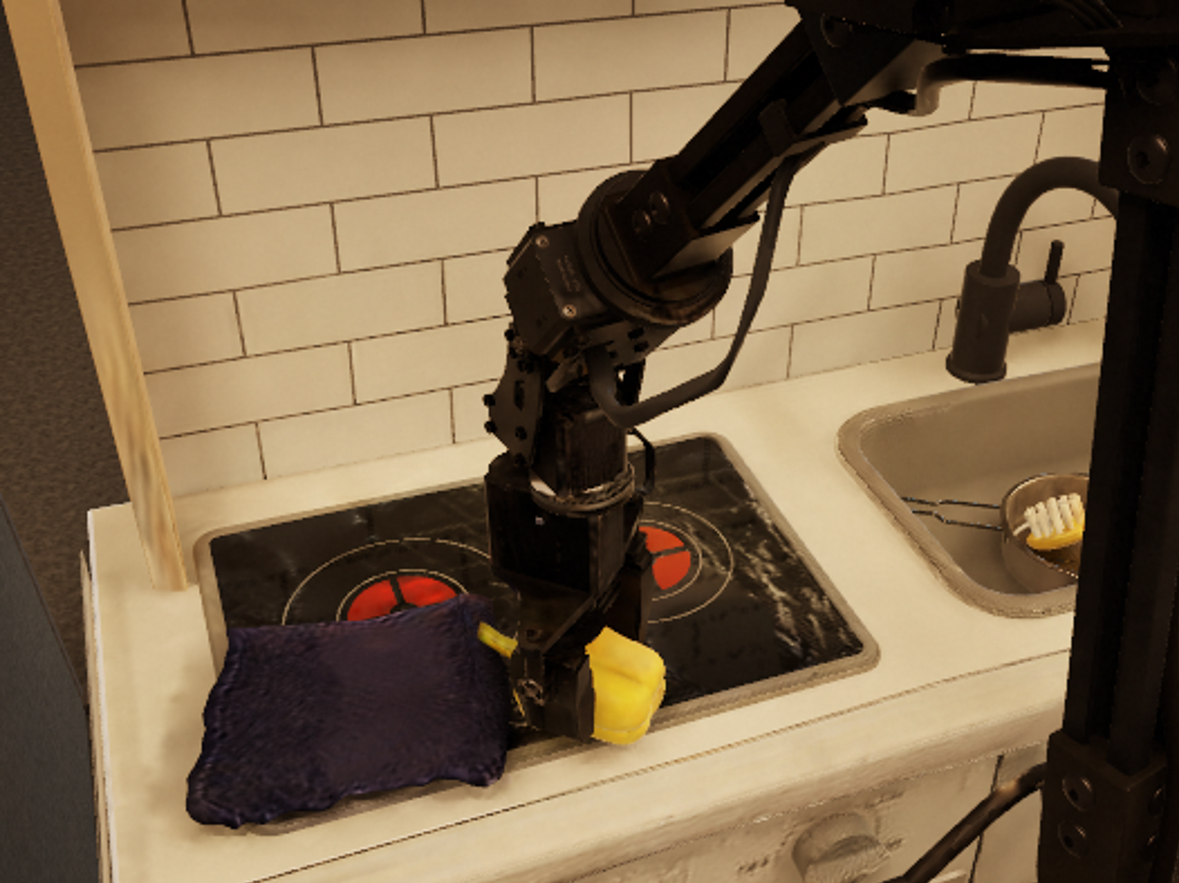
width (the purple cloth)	5 inches
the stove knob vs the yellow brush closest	The stove knob
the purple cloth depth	22 inches
